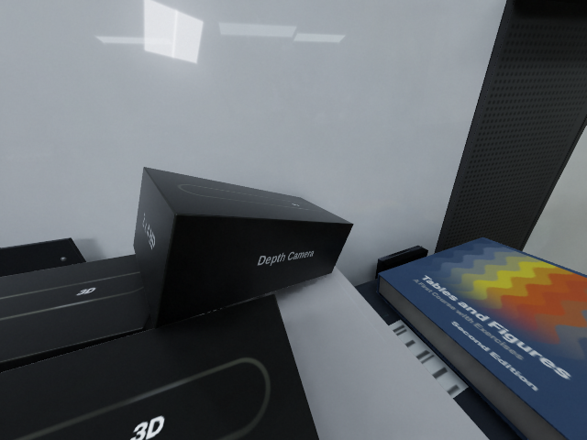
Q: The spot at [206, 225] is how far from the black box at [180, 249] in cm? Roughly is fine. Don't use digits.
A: Two centimetres.
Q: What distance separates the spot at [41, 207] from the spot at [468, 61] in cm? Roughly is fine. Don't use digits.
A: Sixty-three centimetres.
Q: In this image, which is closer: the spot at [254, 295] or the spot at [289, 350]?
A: The spot at [289, 350].
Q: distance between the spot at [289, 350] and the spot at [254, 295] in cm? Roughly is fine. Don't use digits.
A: Seven centimetres.
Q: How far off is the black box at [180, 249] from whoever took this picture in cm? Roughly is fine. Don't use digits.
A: Ten centimetres.
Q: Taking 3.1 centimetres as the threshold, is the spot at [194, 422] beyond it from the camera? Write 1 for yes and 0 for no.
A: 1
